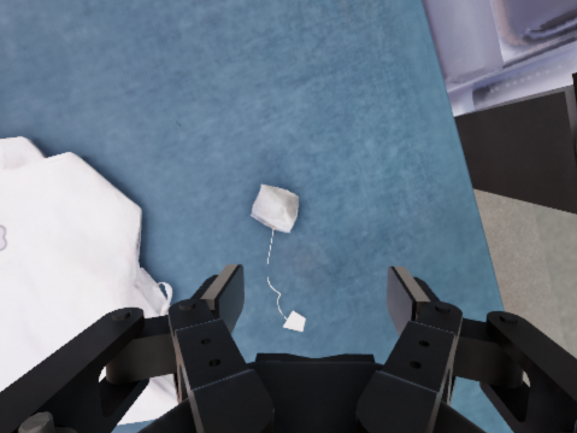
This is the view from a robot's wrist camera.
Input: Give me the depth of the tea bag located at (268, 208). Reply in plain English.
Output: 32.7 cm.
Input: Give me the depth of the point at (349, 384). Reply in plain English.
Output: 7.4 cm.
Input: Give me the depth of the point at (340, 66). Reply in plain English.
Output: 32.0 cm.
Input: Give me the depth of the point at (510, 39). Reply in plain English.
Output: 42.2 cm.
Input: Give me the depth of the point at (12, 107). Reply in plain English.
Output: 36.0 cm.
